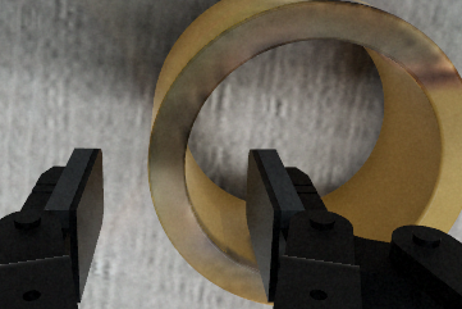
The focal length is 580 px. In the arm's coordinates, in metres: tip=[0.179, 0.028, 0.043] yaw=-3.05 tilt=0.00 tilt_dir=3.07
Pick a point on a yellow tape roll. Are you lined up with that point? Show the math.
Yellow tape roll: at (408, 159)
Going straight down, the gripper lands at: (175, 166)
Offset right in the picture ~ 0.077 m
Offset up in the picture ~ -0.006 m
Picture right, in the arm's axes = (cos(yaw), sin(yaw)) = (cos(-3.05), sin(-3.05)) = (-0.996, -0.091)
Picture up, in the arm's axes = (-sin(yaw), cos(yaw)) = (0.091, -0.996)
Move = offset right * picture right + offset up * picture up = 0.077 * (-0.996, -0.091) + (-0.006) * (0.091, -0.996) = (-0.077, -0.001) m
New position = tip + move = (0.179, 0.028) + (-0.077, -0.001) = (0.102, 0.027) m
Distance to move = sqrt((-0.077)**2 + (-0.001)**2) = 0.077 m
Lined up (within 0.02 m)? 0.077 >= 0.02, so no
